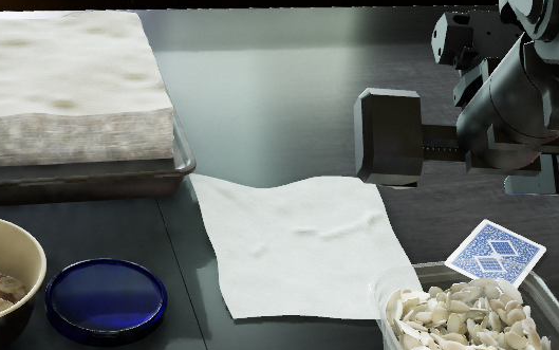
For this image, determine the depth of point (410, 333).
Approximately 64.3 centimetres.
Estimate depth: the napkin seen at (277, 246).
78.4 centimetres from the camera.
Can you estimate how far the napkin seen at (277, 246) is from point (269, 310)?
7.9 centimetres or so.
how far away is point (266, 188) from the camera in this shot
Its depth is about 84.7 centimetres.
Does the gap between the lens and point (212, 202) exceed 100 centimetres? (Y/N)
N.
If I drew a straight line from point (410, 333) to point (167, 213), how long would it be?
Roughly 26.1 centimetres in a straight line.
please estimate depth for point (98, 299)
Close to 69.3 centimetres.
